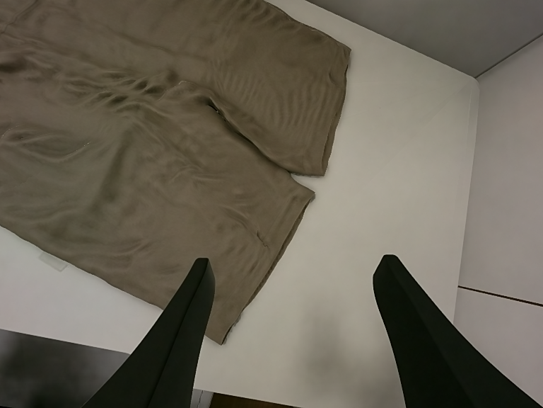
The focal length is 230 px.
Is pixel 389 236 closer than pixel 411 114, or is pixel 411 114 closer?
pixel 389 236

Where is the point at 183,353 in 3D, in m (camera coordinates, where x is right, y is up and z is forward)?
(-0.030, -0.051, 0.081)

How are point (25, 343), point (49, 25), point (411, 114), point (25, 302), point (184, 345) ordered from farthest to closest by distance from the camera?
point (25, 343) > point (411, 114) > point (49, 25) > point (25, 302) > point (184, 345)

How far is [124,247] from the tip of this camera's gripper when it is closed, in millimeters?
269

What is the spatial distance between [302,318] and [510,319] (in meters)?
0.273

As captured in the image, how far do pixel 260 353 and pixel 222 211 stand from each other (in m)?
0.193

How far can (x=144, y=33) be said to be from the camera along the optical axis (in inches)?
13.14

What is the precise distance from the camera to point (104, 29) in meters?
0.324

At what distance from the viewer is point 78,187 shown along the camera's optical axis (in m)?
0.289

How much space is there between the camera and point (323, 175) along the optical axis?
0.348 metres

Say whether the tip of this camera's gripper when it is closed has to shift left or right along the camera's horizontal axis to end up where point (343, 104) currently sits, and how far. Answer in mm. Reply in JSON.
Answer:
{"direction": "right", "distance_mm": 109}

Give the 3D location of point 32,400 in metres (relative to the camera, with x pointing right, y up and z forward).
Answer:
(-0.576, -0.476, 0.587)

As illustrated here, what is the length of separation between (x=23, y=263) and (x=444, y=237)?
578mm

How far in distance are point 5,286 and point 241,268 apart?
263 millimetres

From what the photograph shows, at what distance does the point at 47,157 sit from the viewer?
288 mm

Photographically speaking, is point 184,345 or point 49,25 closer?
point 184,345

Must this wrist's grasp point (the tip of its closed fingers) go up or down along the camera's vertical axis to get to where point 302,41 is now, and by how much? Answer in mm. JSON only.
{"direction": "up", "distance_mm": 285}

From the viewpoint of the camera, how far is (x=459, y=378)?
2.37 inches

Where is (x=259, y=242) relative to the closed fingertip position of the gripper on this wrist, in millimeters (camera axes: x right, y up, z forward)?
(-25, -24, 210)

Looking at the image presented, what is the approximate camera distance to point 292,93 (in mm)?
354

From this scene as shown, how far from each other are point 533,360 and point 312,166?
1.162 ft

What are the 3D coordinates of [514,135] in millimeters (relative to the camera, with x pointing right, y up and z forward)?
(379, 106, 346)

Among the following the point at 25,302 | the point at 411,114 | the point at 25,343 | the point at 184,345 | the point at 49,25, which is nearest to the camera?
the point at 184,345

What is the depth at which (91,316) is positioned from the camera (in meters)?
0.282

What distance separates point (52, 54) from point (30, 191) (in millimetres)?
172

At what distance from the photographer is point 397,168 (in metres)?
0.375
